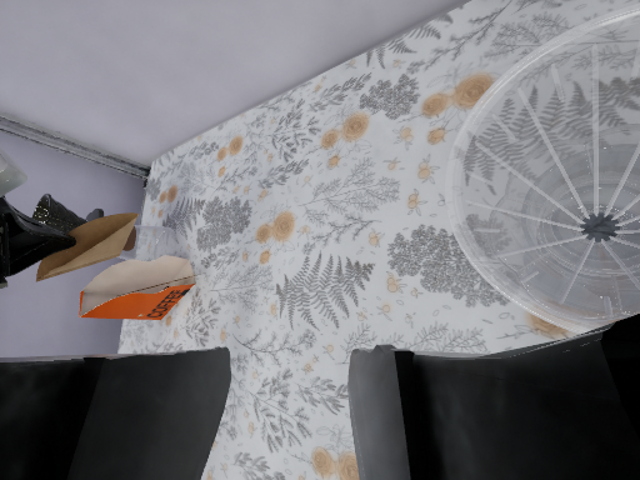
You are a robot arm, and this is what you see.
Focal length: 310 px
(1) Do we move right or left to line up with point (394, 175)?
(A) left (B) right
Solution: B
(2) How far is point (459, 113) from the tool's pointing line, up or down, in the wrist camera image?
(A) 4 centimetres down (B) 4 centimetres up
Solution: B
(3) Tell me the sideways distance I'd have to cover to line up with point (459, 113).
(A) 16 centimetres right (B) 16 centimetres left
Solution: A
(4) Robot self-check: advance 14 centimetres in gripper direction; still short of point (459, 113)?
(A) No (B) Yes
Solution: B
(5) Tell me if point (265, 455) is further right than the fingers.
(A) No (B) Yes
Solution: A
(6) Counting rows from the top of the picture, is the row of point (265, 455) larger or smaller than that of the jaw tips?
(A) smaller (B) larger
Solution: B
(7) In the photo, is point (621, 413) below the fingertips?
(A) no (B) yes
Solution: B
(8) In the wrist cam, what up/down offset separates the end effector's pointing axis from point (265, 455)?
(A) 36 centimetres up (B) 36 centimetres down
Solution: B
